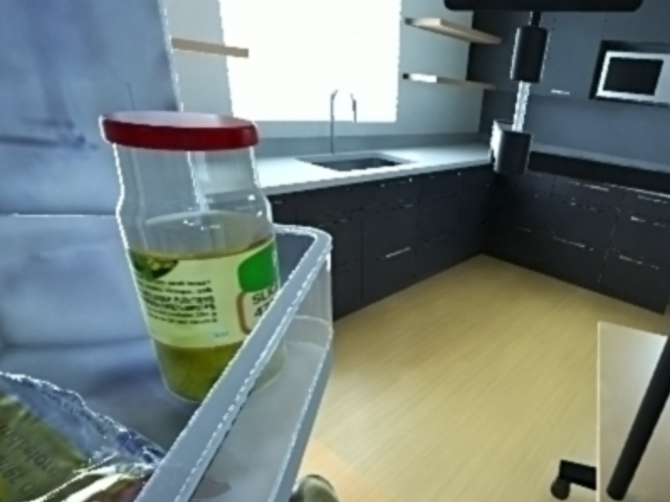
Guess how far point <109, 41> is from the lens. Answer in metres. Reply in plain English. Point <109, 41> sits 0.288 m from the camera.
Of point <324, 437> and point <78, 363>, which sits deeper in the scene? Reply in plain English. Of point <324, 437> and point <78, 363>, the one with the larger depth is point <324, 437>.
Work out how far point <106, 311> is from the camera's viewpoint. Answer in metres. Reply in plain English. From where the picture was taken, point <106, 311> is about 0.342 m away.
